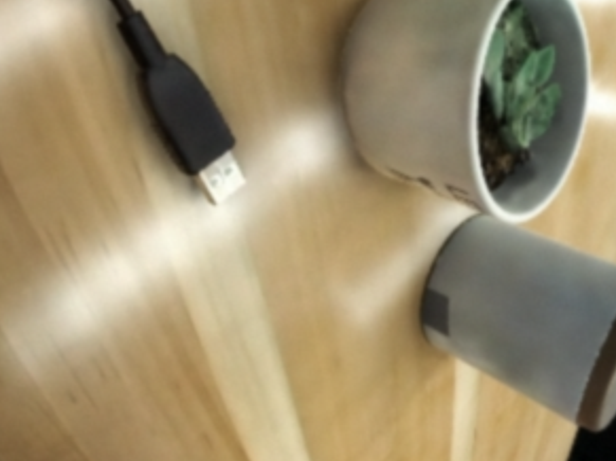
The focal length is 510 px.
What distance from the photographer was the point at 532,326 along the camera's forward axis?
18.7 cm

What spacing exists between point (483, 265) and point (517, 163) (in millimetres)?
51

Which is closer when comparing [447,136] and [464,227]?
[447,136]

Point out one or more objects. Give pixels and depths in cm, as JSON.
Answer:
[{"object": "black cable", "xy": [170, 115], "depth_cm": 12.3}, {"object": "cylinder", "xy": [519, 292], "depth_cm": 19.5}, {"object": "white plant pot", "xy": [490, 91], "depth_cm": 14.1}]

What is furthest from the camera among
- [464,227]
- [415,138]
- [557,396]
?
[464,227]

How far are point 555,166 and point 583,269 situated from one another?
1.85 inches

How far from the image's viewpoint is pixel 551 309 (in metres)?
0.183

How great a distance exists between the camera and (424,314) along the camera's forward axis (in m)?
0.231

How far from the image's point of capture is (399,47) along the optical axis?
0.139 m

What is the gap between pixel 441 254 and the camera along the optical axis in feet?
0.742

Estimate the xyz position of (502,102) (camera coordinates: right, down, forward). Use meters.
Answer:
(0.060, -0.040, 0.148)

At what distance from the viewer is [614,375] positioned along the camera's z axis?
16.1 centimetres

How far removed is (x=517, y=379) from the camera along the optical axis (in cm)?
19.7

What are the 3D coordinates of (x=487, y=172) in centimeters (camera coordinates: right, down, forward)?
(6.2, -2.1, 16.9)

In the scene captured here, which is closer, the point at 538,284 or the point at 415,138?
the point at 415,138

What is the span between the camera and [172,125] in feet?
0.408

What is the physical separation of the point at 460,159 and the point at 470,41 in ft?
0.104
